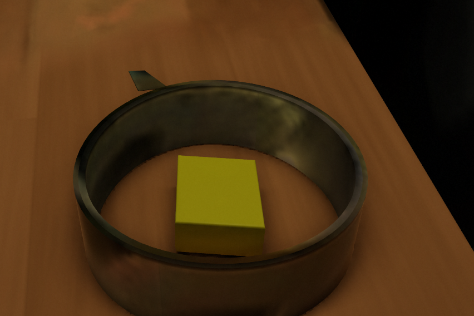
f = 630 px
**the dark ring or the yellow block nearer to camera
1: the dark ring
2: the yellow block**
2: the yellow block

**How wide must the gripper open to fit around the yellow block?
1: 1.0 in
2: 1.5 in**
1: 1.0 in

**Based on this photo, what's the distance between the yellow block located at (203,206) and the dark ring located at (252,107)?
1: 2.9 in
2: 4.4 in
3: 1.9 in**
3: 1.9 in

